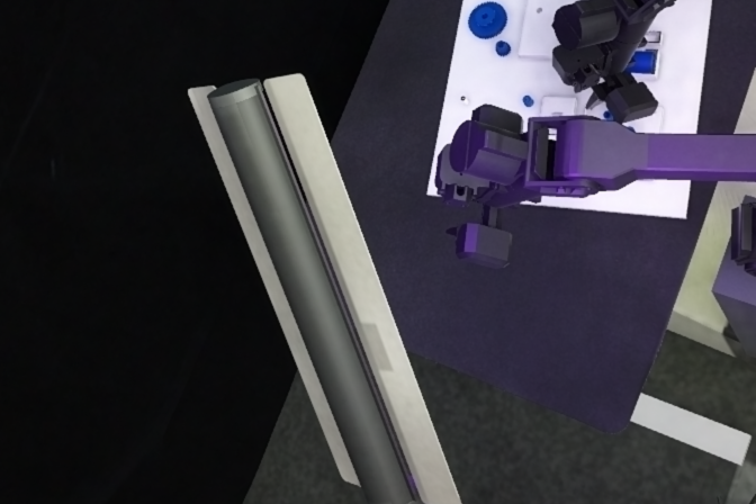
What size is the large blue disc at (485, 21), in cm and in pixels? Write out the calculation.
Real size: about 6.2 cm
Opposite edges: (473, 34), (501, 6)
Apparent size = sqrt((501 - 473)^2 + (34 - 6)^2) = 40 px
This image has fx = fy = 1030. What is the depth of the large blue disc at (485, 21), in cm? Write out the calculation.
Depth = focal length * real size / apparent size = 1030 * 6.2 / 40 = 159.7 cm
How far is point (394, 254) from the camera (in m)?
1.593
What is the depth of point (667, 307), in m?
1.392
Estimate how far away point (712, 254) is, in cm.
193.0
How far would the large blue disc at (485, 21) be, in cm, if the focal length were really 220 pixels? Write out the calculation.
Depth = focal length * real size / apparent size = 220 * 6.2 / 40 = 34.1 cm
